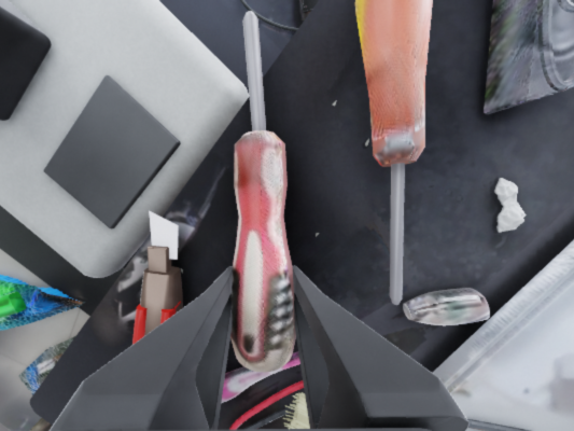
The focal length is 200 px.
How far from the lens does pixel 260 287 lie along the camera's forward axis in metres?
0.09

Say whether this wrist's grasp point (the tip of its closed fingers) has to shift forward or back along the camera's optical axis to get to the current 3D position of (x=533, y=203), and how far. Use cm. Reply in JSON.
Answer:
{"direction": "forward", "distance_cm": 2.2}

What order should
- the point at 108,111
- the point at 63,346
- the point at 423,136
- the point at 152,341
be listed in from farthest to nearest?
the point at 63,346, the point at 108,111, the point at 423,136, the point at 152,341

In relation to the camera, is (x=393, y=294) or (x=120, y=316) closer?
(x=393, y=294)

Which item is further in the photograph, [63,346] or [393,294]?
[63,346]

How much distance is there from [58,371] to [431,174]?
310 millimetres

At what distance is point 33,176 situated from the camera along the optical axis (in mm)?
292

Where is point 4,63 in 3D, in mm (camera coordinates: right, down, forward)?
(-400, -215, 231)

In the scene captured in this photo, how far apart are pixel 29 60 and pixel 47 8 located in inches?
3.30

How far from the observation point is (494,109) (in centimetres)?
11.5

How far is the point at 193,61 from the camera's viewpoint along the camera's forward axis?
283mm

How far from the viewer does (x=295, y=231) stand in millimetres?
131

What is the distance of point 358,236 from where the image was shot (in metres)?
0.13

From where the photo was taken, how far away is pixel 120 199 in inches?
11.93

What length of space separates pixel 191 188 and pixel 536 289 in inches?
8.04

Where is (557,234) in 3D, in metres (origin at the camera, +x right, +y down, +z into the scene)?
(0.158, 0.011, 0.142)

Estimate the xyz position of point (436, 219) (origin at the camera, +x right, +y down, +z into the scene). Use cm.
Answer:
(8.9, 0.2, 13.5)

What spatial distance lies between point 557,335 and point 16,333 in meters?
1.17

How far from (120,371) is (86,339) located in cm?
16.6

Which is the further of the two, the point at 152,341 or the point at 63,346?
the point at 63,346

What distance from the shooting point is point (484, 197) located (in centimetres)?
13.5

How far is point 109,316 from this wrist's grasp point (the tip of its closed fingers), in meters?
0.13

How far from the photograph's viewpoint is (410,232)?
13.6 centimetres

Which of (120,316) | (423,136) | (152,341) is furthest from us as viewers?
(120,316)

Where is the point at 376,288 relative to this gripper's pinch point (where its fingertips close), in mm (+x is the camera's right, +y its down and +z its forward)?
(72, 14, 26)

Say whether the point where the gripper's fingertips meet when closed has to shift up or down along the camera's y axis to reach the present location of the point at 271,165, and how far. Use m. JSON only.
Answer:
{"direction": "up", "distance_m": 0.057}

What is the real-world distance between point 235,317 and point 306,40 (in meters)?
0.15
